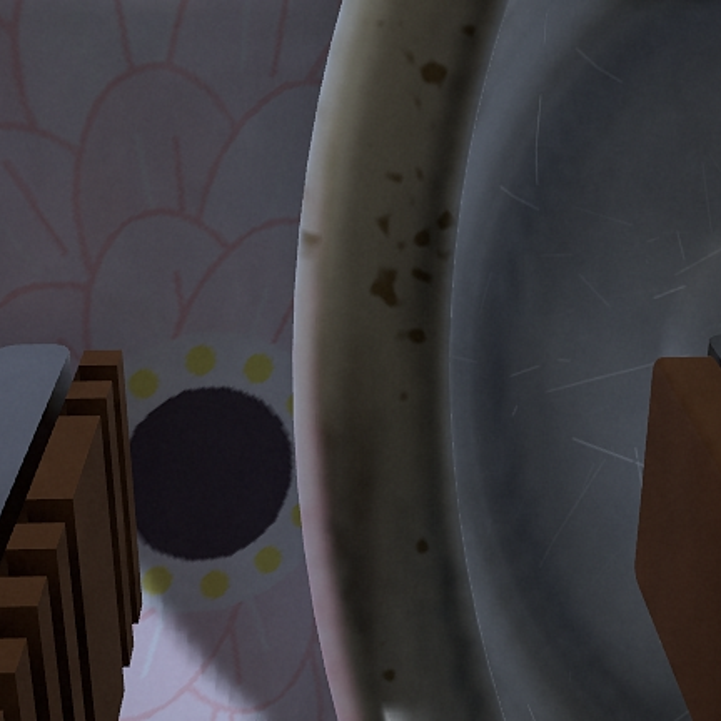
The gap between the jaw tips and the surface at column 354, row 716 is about twenty-seven millimetres.
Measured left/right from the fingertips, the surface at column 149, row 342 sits twenty-three millimetres left.
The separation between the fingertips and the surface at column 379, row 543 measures twenty-one millimetres.
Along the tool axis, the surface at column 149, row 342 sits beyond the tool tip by seventy-seven millimetres.
